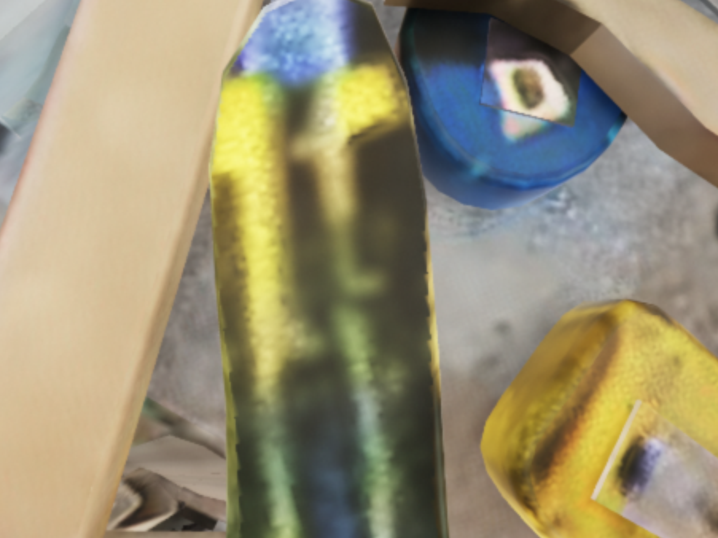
<question>The surface at (312, 333) vs the surface at (639, 8), which is nearer the lens?</question>
<answer>The surface at (312, 333)</answer>
<question>Where along the depth axis is the surface at (10, 527), counting from the camera in cm?</question>
<answer>9 cm</answer>
<question>need distance the surface at (312, 333) to the yellow tape measure located at (629, 463)
I need it in cm.</question>
<answer>9 cm</answer>
<question>What's the length of the vector from the surface at (666, 370) to the surface at (424, 449) in cm?</question>
<answer>9 cm</answer>
<question>At what distance from the camera does the surface at (666, 370) appear in cm?</question>
<answer>12 cm</answer>
<question>What depth does the camera see the yellow tape measure located at (629, 463) at in cm?</question>
<answer>11 cm</answer>
<question>What distance separates the surface at (444, 78) from the camera in cm?</question>
<answer>12 cm</answer>
<question>How far away from the viewer does the surface at (424, 449) sit in cm?</question>
<answer>7 cm</answer>
